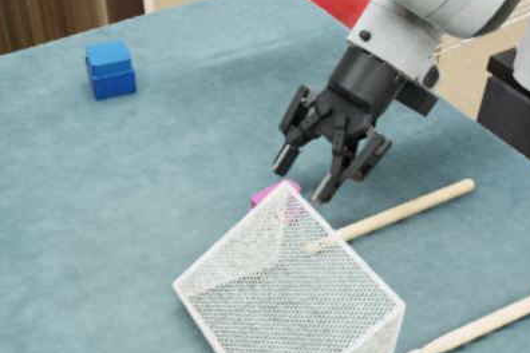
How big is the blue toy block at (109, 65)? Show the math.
True size ≈ 8.2 cm
Endpoints: (105, 42), (115, 97)
Apparent size = √((115 − 105)² + (97 − 42)²) = 56 px
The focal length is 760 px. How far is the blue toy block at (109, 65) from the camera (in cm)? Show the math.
Depth = focal length × true size ÷ apparent size = 760 × 8.2 ÷ 56 = 111.3 cm
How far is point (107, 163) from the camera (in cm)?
102.7
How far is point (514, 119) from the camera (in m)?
1.089
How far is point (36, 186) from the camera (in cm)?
100.4
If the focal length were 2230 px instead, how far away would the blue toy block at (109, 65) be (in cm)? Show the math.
Depth = focal length × true size ÷ apparent size = 2230 × 8.2 ÷ 56 = 326.5 cm
